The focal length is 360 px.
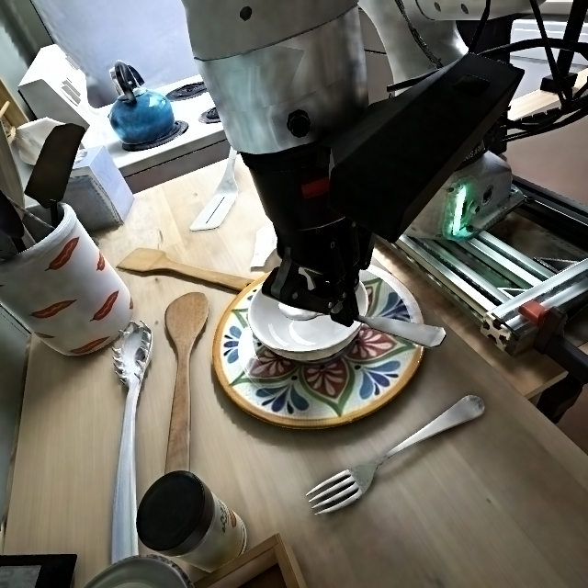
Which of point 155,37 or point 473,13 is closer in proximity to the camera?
point 473,13

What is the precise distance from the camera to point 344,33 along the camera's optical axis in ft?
0.55

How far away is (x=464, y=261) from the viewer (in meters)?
0.59

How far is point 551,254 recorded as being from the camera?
0.56 metres

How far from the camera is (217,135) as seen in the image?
3.581 ft

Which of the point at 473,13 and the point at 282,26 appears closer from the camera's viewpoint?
the point at 282,26

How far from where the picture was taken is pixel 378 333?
44.8 cm

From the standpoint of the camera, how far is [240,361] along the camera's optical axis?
0.45m

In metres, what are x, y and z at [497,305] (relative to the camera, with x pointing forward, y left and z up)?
(0.481, -0.268, -0.015)

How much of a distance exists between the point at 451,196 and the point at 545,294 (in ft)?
0.60

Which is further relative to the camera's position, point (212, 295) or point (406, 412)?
point (212, 295)

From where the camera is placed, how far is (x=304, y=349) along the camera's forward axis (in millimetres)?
440

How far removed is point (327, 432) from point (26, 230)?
475mm

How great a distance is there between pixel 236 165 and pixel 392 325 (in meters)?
0.71

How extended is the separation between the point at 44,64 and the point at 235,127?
1.20m

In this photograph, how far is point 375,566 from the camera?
0.971ft

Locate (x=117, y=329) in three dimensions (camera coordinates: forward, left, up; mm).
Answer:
(535, 259, -52)
